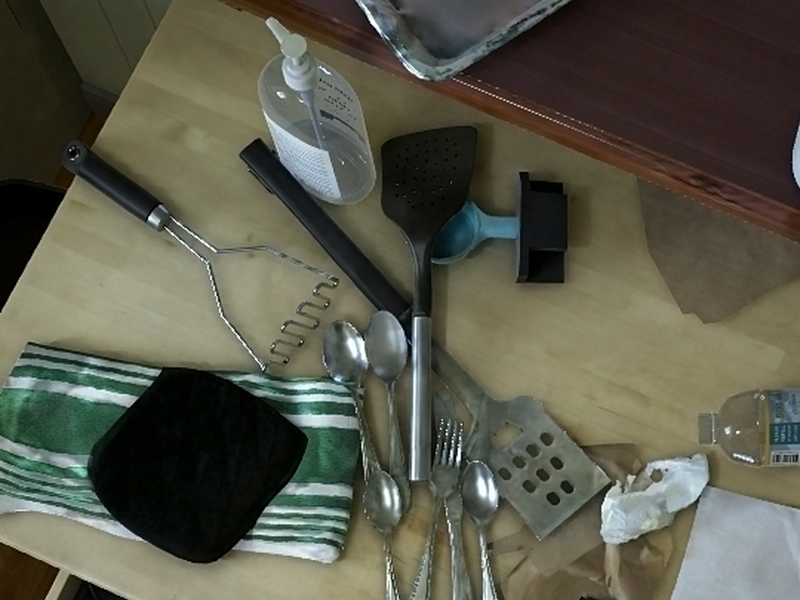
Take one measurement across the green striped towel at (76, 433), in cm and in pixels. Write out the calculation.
Real span ≈ 15.6 cm
Edges: (68, 518), (84, 352)
Apparent span = sqrt((84 - 68)^2 + (518 - 352)^2) = 167 px
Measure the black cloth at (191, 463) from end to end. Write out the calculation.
Real span ≈ 16.7 cm
Edges: (135, 534), (249, 392)
Apparent span = sqrt((249 - 135)^2 + (534 - 392)^2) = 182 px
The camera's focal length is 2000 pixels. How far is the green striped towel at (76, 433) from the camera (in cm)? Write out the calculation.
Distance = focal length * real span / apparent span = 2000 * 15.6 / 167 = 186.8 cm
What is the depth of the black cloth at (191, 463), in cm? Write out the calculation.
Distance = focal length * real span / apparent span = 2000 * 16.7 / 182 = 183.5 cm
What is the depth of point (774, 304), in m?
1.918
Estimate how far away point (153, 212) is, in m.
1.909
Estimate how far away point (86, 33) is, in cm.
268.5
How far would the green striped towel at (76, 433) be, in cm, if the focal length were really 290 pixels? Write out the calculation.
Distance = focal length * real span / apparent span = 290 * 15.6 / 167 = 27.1 cm
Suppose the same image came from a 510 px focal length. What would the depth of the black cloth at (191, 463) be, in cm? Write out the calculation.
Distance = focal length * real span / apparent span = 510 * 16.7 / 182 = 46.8 cm
